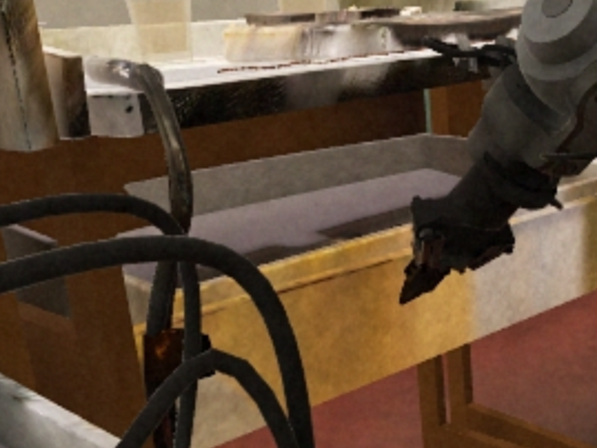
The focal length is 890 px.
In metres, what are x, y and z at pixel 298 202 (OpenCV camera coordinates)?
(0.002, -0.028, 1.244)

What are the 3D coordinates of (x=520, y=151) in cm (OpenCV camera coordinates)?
(15.4, -5.0, 60.6)

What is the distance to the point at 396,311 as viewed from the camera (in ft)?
2.558

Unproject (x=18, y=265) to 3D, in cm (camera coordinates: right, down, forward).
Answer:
(-10.6, 1.7, 35.2)

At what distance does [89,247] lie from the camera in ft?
1.217

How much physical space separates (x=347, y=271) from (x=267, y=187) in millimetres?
523

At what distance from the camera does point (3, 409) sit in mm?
507

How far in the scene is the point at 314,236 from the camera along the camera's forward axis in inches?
43.49

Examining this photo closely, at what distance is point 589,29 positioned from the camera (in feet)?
1.763

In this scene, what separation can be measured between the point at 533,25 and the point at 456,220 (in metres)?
0.170

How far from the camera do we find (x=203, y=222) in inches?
45.93

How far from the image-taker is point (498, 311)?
0.861 meters

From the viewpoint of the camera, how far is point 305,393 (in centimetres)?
42.8

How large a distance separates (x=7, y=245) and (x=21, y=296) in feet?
0.176

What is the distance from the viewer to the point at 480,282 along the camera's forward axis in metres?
0.840

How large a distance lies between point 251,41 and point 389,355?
33.1 centimetres
